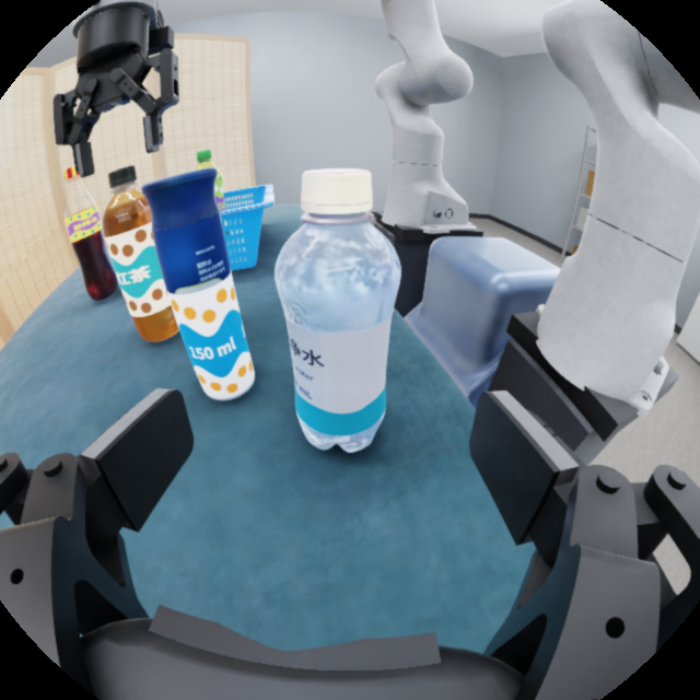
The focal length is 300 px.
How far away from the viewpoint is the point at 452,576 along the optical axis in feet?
0.404

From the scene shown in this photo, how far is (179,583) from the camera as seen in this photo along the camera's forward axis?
0.112m

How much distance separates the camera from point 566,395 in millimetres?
231

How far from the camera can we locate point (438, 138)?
472 millimetres

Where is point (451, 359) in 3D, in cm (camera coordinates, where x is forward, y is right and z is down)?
(50.6, 18.0, 1.7)

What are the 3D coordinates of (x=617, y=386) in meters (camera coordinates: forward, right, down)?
(0.188, 0.239, 0.033)

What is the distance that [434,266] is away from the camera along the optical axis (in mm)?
507

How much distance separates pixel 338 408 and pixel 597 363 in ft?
0.743

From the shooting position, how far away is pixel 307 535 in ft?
0.480

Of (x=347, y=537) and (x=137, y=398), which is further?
(x=137, y=398)

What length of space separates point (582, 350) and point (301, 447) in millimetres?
248

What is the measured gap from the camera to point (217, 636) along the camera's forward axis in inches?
0.72

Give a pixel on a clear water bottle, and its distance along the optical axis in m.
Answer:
(314, 279), 0.113 m

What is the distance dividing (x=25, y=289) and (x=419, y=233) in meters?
1.408

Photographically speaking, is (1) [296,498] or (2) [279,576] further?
(1) [296,498]

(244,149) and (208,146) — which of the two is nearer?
(208,146)

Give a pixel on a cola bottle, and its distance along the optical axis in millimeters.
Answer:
[80,210], 287 millimeters

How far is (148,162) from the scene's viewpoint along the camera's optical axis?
905mm

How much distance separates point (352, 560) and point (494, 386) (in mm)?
275
